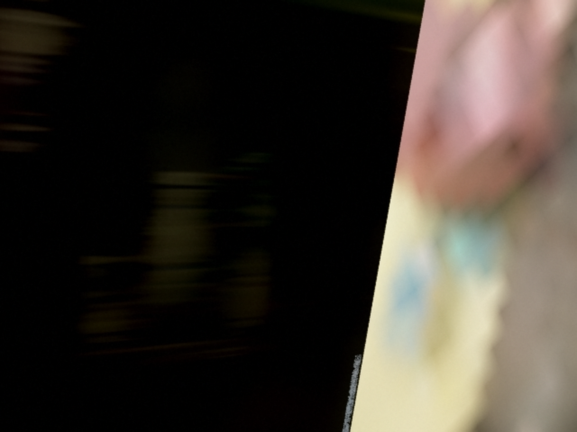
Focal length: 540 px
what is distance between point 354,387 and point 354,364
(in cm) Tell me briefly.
Close to 5 cm.
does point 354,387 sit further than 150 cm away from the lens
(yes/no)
no
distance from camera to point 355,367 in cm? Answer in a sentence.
The depth is 101 cm.
